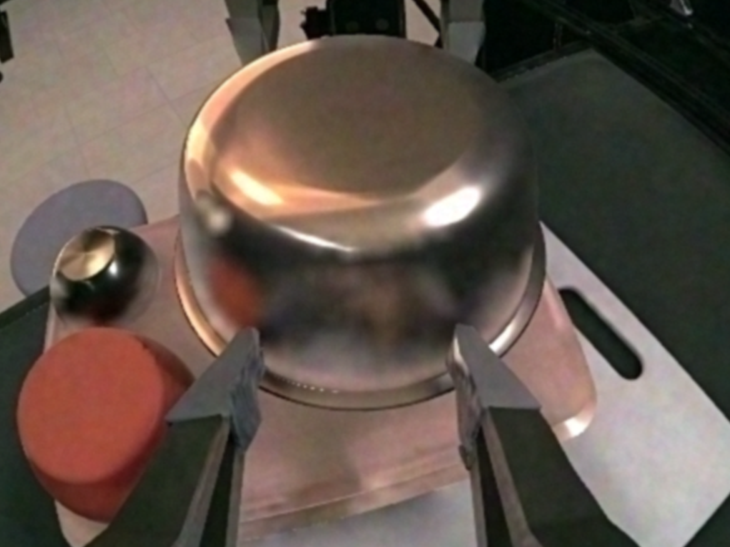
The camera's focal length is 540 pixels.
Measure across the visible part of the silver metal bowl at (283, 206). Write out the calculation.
True size ≈ 9.1 cm
Edge pixels: (179, 223), (540, 223)
Size in pixels = 540 − 179 = 361 px
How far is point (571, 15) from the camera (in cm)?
54.6
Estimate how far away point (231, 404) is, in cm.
11.0
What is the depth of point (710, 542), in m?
0.250
